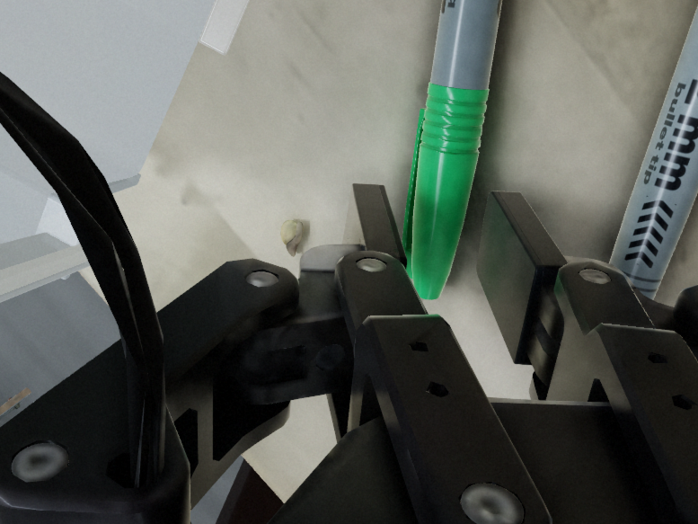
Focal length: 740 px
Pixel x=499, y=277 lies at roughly 15.7 cm from the camera.
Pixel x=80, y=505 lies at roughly 7.4 cm from the camera.
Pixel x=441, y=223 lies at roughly 16.9 cm from the camera.
